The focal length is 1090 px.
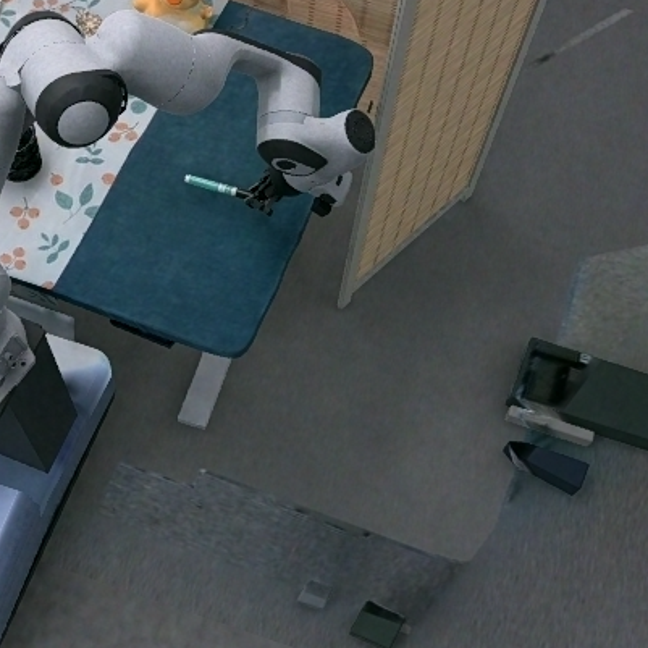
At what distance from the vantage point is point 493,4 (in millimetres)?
2054

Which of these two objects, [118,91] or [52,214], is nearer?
[118,91]

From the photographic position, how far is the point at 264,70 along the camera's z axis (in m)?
1.661

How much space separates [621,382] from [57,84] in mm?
1757

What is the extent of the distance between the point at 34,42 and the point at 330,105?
810 millimetres

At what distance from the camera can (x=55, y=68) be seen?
4.508ft

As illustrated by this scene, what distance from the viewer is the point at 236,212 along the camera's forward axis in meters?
2.008

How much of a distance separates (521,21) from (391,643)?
4.472ft

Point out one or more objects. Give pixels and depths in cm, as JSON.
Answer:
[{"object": "light grey slab", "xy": [547, 425], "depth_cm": 265.8}, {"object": "dark rectangular box", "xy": [595, 387], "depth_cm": 268.1}]

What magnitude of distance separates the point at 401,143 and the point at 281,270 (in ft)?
1.466

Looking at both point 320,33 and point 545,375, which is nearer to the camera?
point 320,33

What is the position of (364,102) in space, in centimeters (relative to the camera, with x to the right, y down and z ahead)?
(10.5, -57.6, 285.2)

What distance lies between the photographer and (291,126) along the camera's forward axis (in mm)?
1655

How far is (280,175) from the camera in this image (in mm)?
1819

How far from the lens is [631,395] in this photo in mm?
2679

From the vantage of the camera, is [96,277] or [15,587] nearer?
[96,277]

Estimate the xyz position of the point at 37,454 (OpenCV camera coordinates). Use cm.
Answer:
(-56.6, 25.9, 215.2)

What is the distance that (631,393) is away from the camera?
8.794 ft
